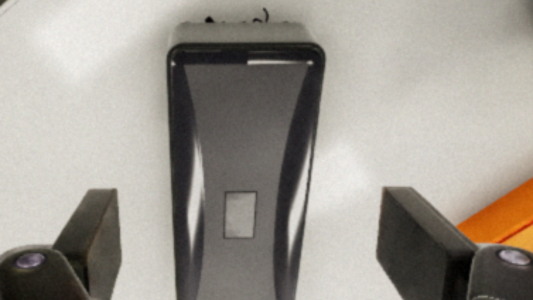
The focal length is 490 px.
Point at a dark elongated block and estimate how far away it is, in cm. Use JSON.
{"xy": [242, 268], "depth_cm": 18.6}
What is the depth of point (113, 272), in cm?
12.1
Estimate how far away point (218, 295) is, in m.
0.193
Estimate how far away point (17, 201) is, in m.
0.204
